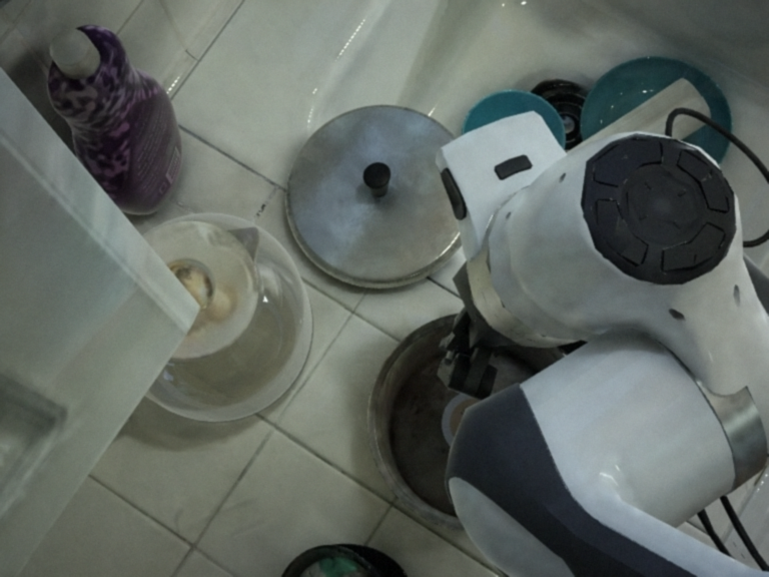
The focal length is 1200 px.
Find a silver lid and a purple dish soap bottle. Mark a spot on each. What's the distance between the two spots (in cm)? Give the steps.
Silver lid: at (339, 177), depth: about 97.8 cm
Purple dish soap bottle: at (100, 99), depth: about 82.3 cm
Offset across the image: about 16.3 cm
Depth offset = 97.8 - 82.3 = 15.5 cm
Total distance = sqrt(offset across the image^2 + depth offset^2) = sqrt(16.3^2 + 15.5^2) = 22.5 cm
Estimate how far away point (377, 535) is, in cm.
92.4
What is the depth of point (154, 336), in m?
0.438
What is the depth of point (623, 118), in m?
1.128
